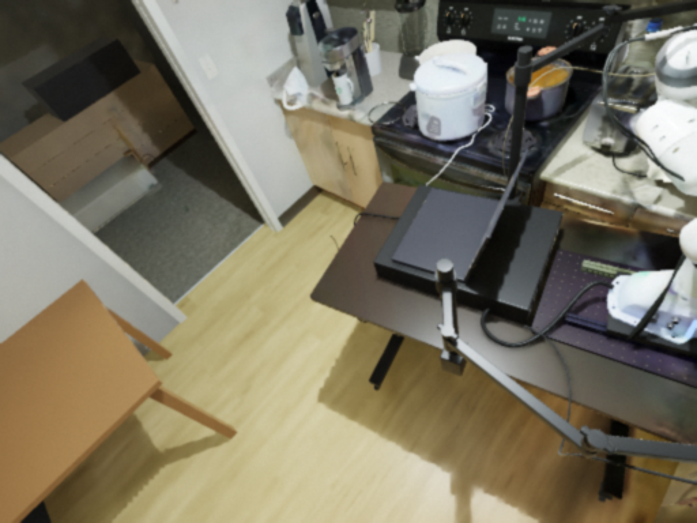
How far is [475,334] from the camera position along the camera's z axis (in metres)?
1.102

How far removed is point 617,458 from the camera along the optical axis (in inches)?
57.76

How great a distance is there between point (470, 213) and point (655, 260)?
1.747 ft

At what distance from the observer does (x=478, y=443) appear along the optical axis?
1.694 meters

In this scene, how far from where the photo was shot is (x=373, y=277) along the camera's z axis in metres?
1.310

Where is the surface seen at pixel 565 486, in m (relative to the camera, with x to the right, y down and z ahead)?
(0.869, 0.902, 1.527)

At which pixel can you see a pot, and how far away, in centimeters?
(547, 100), 141.9 centimeters

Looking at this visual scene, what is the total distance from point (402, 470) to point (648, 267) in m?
1.264

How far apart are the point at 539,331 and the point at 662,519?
2.807 ft

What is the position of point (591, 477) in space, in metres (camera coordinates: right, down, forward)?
(0.972, 0.863, 1.525)

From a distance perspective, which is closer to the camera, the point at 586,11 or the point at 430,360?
the point at 586,11

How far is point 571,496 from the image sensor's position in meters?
1.505

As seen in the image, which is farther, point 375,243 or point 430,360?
point 430,360

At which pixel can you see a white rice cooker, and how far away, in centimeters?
(452,111), 142.3 centimeters

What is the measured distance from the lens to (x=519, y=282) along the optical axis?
1.070 meters

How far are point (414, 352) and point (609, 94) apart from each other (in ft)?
4.531

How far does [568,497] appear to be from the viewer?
1505 mm

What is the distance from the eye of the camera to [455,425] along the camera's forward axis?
176.0 centimetres

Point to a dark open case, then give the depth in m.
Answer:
(458, 226), 1.217 m

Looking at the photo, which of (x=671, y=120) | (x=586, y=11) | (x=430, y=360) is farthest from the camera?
(x=430, y=360)
